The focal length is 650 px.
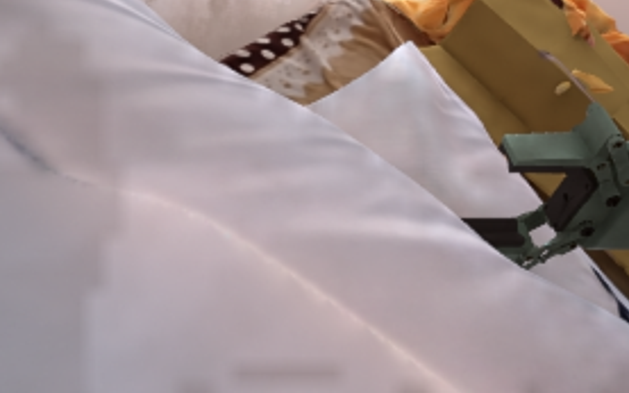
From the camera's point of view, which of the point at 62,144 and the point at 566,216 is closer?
the point at 62,144

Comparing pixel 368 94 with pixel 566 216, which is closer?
pixel 566 216

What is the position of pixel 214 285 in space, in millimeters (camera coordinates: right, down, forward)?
(-39, 35, 262)

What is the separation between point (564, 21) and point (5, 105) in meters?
1.213

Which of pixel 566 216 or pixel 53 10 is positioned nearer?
pixel 53 10

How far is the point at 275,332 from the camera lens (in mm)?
254

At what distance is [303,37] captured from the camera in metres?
1.305

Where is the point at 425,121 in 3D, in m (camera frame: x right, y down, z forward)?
(0.163, -0.110, 0.937)

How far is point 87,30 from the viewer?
343mm

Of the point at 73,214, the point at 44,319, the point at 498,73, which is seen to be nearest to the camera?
the point at 44,319

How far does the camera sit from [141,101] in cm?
32.1

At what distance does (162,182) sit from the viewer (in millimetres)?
292

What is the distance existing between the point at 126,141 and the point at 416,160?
0.652 metres

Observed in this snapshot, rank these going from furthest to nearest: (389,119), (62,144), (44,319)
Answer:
(389,119)
(62,144)
(44,319)

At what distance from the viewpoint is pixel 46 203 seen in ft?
0.898

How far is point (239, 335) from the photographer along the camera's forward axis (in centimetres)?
25.0

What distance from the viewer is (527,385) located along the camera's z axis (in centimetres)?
27.8

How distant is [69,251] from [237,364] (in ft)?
0.267

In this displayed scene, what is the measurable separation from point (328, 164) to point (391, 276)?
0.069 metres

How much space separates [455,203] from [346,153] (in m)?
0.559

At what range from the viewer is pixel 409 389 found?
255 mm

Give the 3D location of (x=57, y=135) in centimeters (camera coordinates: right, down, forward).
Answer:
(-11.7, -2.8, 29.8)

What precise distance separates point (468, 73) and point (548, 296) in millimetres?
1035
